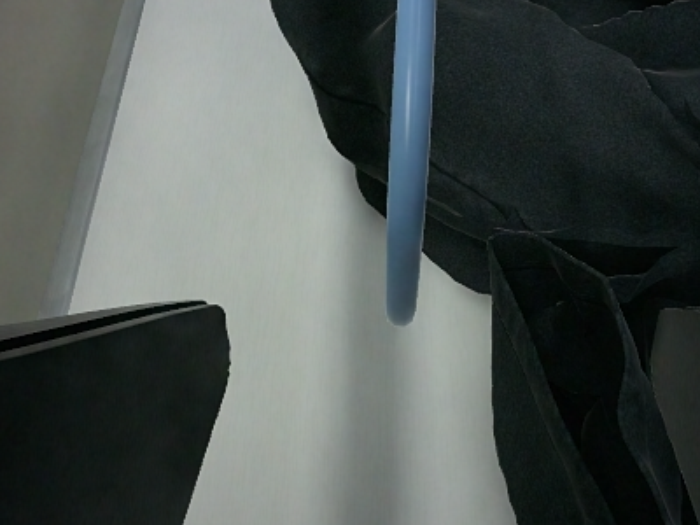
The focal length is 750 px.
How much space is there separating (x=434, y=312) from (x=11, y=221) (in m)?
0.343

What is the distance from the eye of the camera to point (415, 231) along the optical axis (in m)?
0.078

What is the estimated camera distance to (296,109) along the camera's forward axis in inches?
20.39

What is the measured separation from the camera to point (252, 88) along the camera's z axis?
0.549 meters

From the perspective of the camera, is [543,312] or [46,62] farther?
[46,62]

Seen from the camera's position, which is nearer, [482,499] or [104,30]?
[482,499]

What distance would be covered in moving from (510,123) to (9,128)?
0.397m

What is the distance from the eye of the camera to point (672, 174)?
0.332 metres

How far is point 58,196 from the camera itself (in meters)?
0.614

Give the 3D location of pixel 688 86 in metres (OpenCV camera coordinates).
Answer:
(0.154, -0.080, 0.327)

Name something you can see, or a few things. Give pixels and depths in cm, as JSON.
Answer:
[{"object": "light blue hanger", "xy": [413, 95], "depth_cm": 7.2}]

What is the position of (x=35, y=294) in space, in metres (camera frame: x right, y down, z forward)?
(-0.230, 0.024, 0.579)

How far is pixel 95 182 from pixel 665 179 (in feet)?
1.407

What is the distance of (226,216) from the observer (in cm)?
50.3

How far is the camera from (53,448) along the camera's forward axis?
6.4 centimetres

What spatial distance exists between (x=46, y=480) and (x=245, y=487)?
0.358 meters

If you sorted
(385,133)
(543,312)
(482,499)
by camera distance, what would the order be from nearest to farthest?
(543,312) → (482,499) → (385,133)

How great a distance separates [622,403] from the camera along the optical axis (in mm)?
255
